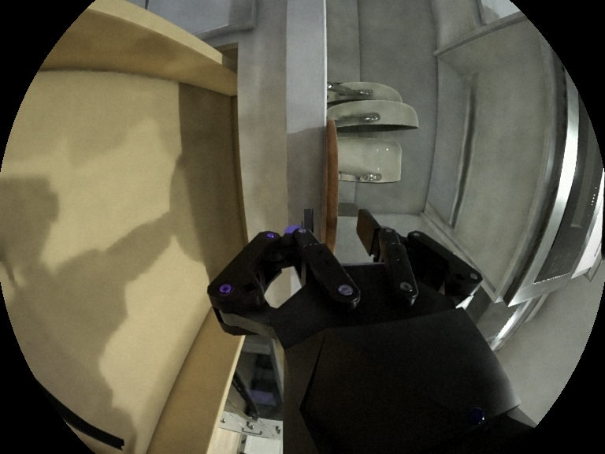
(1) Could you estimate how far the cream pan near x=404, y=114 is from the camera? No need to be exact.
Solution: 44 centimetres
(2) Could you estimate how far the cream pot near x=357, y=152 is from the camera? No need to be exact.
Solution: 52 centimetres
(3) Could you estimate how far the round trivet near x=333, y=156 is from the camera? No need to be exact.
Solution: 16 centimetres
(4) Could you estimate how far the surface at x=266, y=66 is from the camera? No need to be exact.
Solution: 18 centimetres
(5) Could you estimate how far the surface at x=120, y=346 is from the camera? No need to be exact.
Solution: 12 centimetres
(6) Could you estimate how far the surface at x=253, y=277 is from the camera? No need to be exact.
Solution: 9 centimetres
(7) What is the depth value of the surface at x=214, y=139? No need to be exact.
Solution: 32 centimetres
